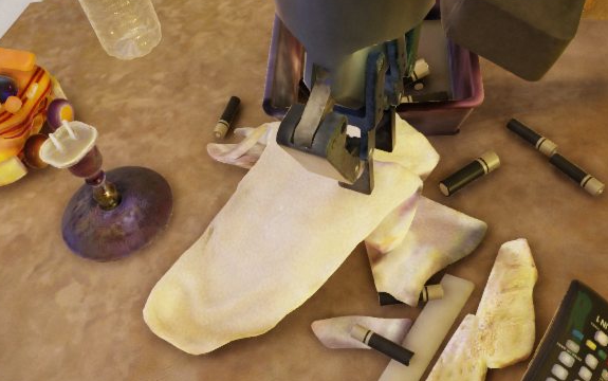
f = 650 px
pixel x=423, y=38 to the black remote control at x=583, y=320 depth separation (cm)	23
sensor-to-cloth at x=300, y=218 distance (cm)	41
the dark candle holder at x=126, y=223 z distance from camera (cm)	51
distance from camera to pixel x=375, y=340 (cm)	42
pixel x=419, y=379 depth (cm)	41
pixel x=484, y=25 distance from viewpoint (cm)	20
